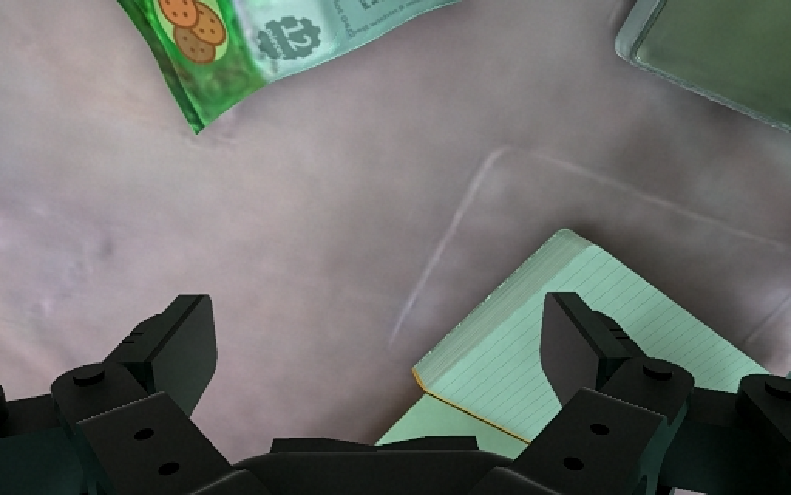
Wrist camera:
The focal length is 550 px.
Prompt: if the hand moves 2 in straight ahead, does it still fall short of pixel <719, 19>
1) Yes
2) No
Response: 1)

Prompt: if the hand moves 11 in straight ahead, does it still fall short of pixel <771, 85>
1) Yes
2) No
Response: 2)

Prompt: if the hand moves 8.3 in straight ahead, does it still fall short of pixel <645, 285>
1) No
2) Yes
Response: 1)

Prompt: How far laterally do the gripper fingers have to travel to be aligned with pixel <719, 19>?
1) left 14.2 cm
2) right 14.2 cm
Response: 2)

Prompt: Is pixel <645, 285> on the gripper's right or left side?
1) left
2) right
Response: 2)

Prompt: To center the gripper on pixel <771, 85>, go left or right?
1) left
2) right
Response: 2)

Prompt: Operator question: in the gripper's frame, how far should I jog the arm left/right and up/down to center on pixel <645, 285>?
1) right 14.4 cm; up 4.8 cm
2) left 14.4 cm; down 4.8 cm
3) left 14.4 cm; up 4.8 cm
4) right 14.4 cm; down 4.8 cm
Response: 4)

